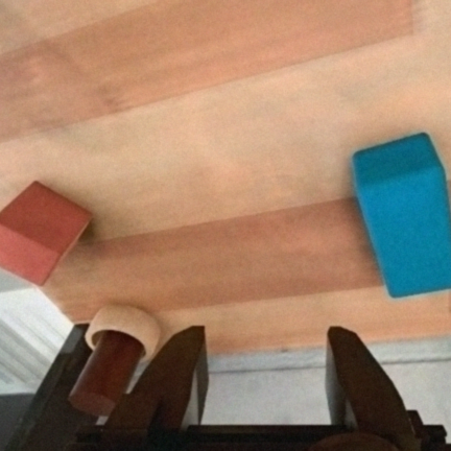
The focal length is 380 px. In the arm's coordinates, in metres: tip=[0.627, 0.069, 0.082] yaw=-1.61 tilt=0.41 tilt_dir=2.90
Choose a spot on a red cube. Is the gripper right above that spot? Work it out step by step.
Red cube: at (41, 218)
Where the gripper would land: (282, 247)
Gap right in the picture ≈ -0.103 m
Gap up in the picture ≈ 0.025 m
Picture right, in the arm's axes = (cos(yaw), sin(yaw)) = (cos(-1.61), sin(-1.61)) = (-0.039, -0.999)
Picture up, in the arm's axes = (-sin(yaw), cos(yaw)) = (0.999, -0.039)
Move = gap right × picture right + gap up × picture up = -0.103 × (-0.039, -0.999) + 0.025 × (0.999, -0.039) = (0.029, 0.102) m
Goal = tip + move = (0.627, 0.069) + (0.029, 0.102) = (0.656, 0.171) m
Length of the move = √(0.029² + 0.102²) = 0.106 m
Lined up (within 0.02 m)? 0.106 ≥ 0.02, so no
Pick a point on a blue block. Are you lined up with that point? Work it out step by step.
Blue block: at (406, 214)
Where the gripper would land: (282, 247)
Gap right in the picture ≈ 0.046 m
Gap up in the picture ≈ 0.045 m
Picture right, in the arm's axes = (cos(yaw), sin(yaw)) = (cos(-1.61), sin(-1.61)) = (-0.039, -0.999)
Picture up, in the arm's axes = (-sin(yaw), cos(yaw)) = (0.999, -0.039)
Move = gap right × picture right + gap up × picture up = 0.046 × (-0.039, -0.999) + 0.045 × (0.999, -0.039) = (0.043, -0.048) m
Goal = tip + move = (0.627, 0.069) + (0.043, -0.048) = (0.670, 0.021) m
Length of the move = √(0.043² + (-0.048)²) = 0.064 m
Lined up (within 0.02 m)? 0.064 ≥ 0.02, so no
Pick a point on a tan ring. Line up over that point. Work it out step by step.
Tan ring: at (112, 318)
Where the gripper would land: (282, 247)
Gap right in the picture ≈ -0.098 m
Gap up in the picture ≈ -0.055 m
Picture right, in the arm's axes = (cos(yaw), sin(yaw)) = (cos(-1.61), sin(-1.61)) = (-0.039, -0.999)
Picture up, in the arm's axes = (-sin(yaw), cos(yaw)) = (0.999, -0.039)
Move = gap right × picture right + gap up × picture up = -0.098 × (-0.039, -0.999) + (-0.055) × (0.999, -0.039) = (-0.051, 0.100) m
Goal = tip + move = (0.627, 0.069) + (-0.051, 0.100) = (0.576, 0.169) m
Length of the move = √((-0.051)² + 0.100²) = 0.112 m
Already lined up (within 0.02 m)? 0.112 ≥ 0.02, so no
